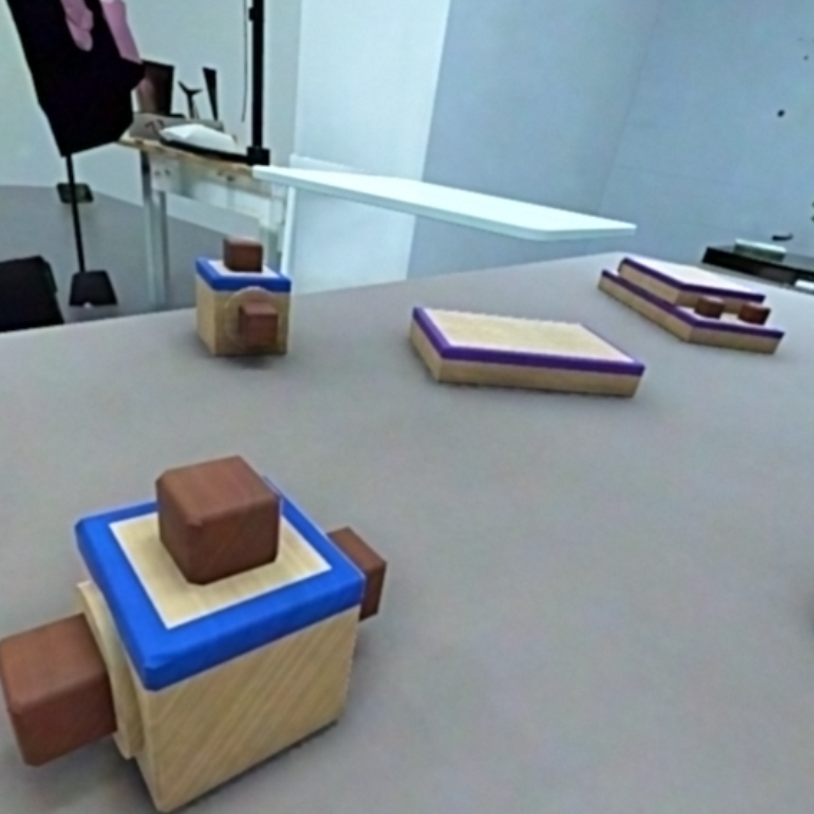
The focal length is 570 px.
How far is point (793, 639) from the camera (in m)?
0.13
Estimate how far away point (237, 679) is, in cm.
7.4
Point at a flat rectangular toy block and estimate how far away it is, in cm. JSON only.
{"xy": [569, 348], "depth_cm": 26.1}
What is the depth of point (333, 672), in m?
0.09
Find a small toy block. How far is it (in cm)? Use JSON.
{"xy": [174, 587], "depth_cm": 7.4}
